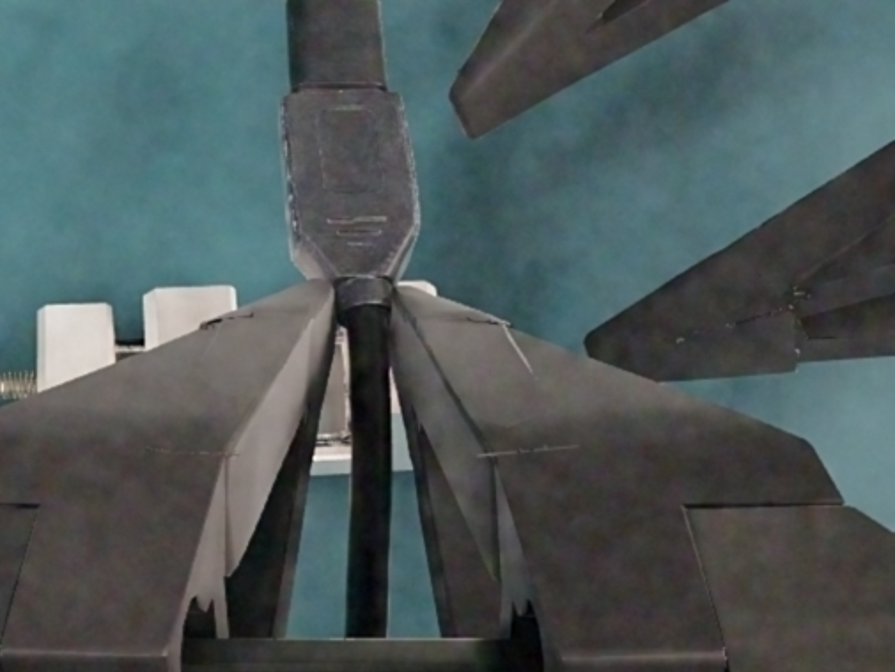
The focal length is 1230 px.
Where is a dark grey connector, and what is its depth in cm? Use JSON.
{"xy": [367, 179], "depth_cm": 16.6}
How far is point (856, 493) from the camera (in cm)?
21.9
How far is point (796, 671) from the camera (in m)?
0.077
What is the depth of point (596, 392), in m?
0.109
